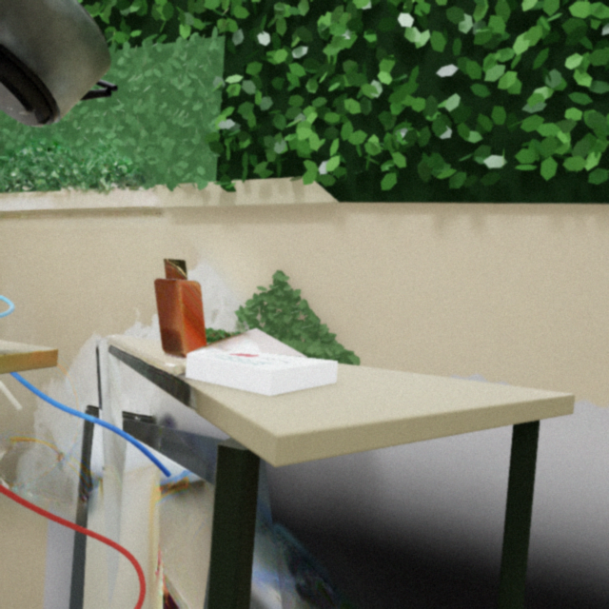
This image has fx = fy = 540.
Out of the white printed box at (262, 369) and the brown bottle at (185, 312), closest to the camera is the white printed box.
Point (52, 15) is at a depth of 29.0 cm.
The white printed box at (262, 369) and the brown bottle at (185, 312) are 16.7 cm apart.
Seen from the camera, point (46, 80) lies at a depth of 30.3 cm.
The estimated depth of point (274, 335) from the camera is 71.5 cm.
